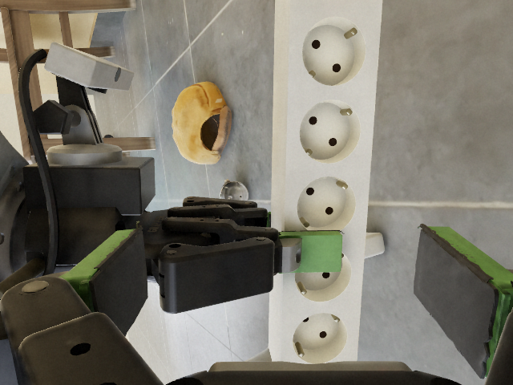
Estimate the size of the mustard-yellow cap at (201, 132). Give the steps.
Physical span ≈ 18.7 cm
Edges: (201, 82), (201, 164)
Span in the image = 164 - 82 = 82 px
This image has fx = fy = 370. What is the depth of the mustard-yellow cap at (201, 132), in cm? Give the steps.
Depth = focal length * physical span / span in the image = 370 * 18.7 / 82 = 84.4 cm
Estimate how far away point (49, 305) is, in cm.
6.4
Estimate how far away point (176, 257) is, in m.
0.166
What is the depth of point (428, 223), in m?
0.410
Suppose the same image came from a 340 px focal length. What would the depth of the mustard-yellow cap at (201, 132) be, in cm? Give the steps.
Depth = focal length * physical span / span in the image = 340 * 18.7 / 82 = 77.5 cm
